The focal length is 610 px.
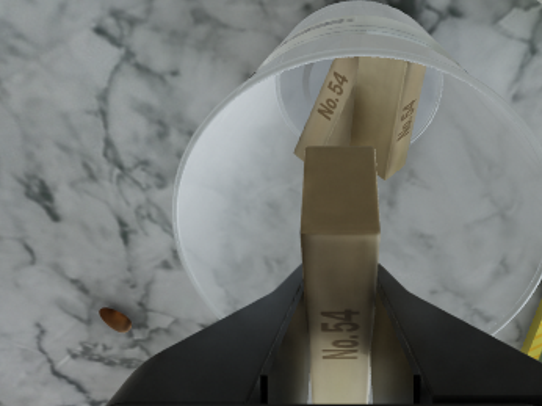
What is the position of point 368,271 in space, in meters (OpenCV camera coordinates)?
(0.020, 0.014, 0.124)

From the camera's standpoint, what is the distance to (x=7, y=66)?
12.69 inches

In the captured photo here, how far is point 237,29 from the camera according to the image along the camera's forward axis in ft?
0.974

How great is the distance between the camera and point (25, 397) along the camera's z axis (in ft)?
1.462

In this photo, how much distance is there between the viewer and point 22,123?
338mm

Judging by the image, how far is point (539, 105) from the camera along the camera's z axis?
0.296 meters

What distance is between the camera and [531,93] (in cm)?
29.3

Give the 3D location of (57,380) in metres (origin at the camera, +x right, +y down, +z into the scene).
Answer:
(-0.140, 0.117, 0.434)

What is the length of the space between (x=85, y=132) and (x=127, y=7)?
7.4 cm

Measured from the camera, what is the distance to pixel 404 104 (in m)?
0.254

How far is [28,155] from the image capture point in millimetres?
348

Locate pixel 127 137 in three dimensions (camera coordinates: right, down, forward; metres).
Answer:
(-0.075, -0.036, 0.334)

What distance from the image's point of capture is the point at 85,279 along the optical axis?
387mm
